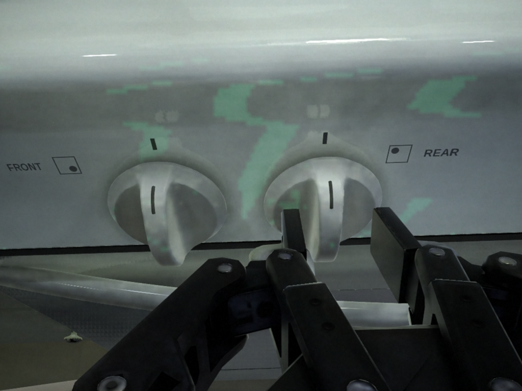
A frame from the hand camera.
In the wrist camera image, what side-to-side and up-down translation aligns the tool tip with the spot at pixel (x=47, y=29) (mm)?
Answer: 114 to the left / 78 up
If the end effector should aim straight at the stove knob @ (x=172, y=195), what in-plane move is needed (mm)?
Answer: 69 to the left / 11 up
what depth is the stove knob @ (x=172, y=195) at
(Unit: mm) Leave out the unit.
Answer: 176
